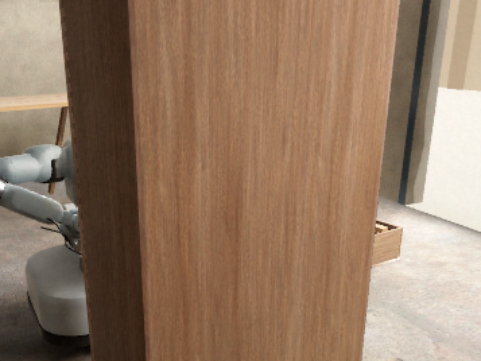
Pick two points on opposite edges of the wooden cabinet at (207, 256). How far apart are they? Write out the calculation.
True size ≈ 74.5 cm
Edges: (82, 256), (371, 256)
Size in the image = 371 - 82 = 289 px
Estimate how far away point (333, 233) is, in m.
1.416
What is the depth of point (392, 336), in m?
2.256
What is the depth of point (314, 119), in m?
1.278
